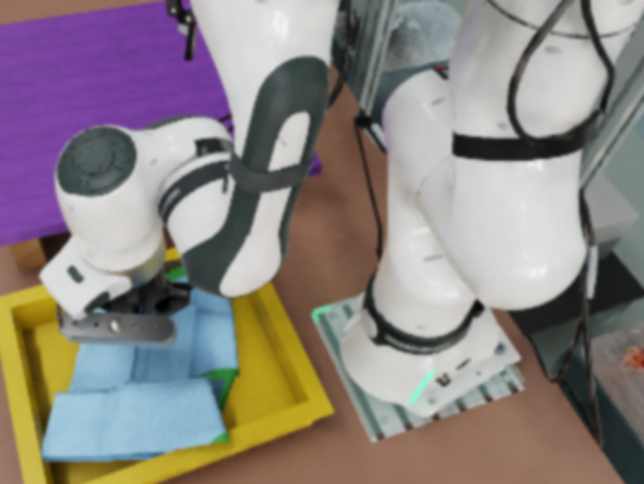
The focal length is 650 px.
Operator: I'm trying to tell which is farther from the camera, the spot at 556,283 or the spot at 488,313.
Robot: spot at 488,313
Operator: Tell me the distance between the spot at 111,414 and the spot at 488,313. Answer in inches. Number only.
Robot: 18.8
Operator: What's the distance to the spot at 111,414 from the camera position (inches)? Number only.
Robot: 28.4
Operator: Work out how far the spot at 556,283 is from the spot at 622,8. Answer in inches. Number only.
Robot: 8.3
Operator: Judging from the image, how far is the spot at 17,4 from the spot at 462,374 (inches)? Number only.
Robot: 43.5
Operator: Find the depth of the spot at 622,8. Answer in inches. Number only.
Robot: 16.3
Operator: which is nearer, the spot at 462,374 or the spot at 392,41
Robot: spot at 462,374
